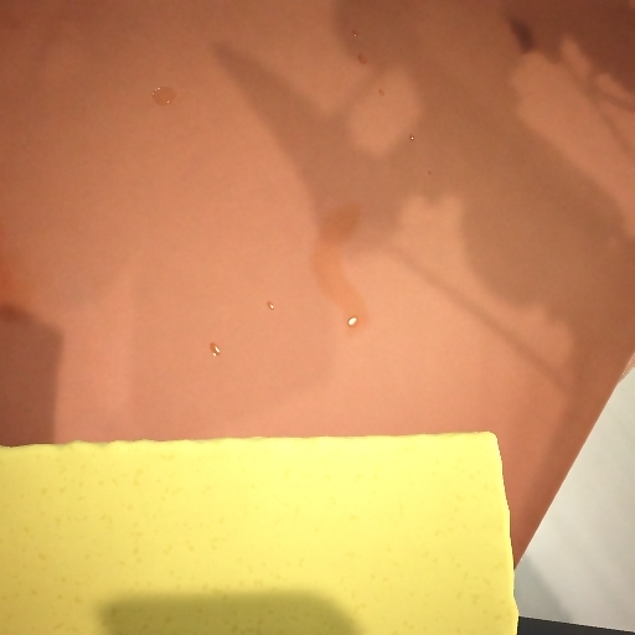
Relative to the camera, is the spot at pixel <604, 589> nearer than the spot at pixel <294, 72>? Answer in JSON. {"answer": false}
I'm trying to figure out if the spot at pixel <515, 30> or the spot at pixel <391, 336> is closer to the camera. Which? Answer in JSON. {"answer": "spot at pixel <391, 336>"}
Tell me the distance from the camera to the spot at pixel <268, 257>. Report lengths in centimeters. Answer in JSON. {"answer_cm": 28.8}
